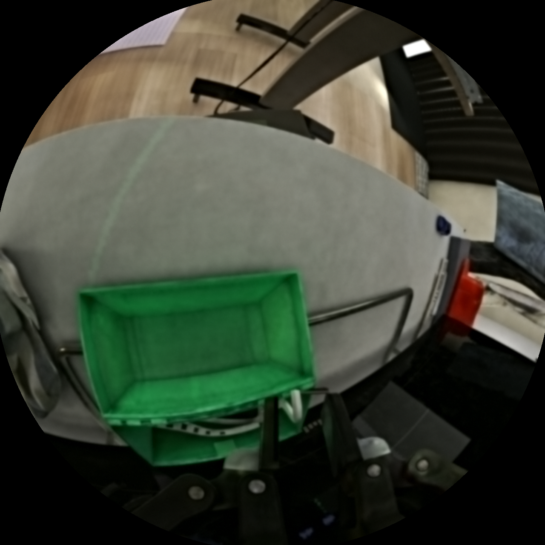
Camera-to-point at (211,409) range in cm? Maybe 8.2 cm.
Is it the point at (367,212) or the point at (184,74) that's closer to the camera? Going with the point at (367,212).
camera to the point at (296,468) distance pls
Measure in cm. 10.0 cm or so.
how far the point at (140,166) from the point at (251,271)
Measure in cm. Close to 10.7 cm.
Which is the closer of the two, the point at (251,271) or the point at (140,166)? The point at (140,166) is nearer.
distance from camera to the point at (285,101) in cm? Somewhere near 48.0 cm.
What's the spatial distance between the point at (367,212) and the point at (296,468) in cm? Best guess: 25.3 cm.
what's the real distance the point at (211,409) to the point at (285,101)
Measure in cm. Roughly 77.8 cm in a straight line.
